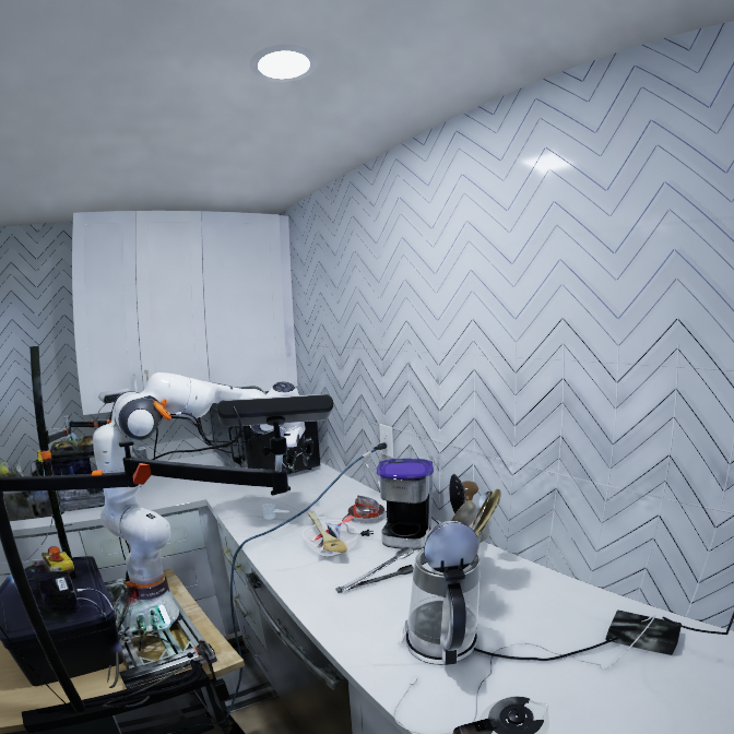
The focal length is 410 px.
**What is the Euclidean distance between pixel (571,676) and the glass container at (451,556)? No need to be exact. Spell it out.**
Thirty-nine centimetres

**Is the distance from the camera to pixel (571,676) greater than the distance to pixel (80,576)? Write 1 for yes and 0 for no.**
0

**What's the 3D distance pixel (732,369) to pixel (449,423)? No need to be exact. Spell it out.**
Eighty-six centimetres

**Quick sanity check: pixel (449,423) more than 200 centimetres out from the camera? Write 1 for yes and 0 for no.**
0

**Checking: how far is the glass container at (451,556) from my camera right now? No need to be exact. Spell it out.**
Seventy-one centimetres

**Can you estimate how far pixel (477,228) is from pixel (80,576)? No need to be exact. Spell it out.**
One hundred fifty-seven centimetres

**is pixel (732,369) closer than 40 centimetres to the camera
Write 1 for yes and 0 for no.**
0

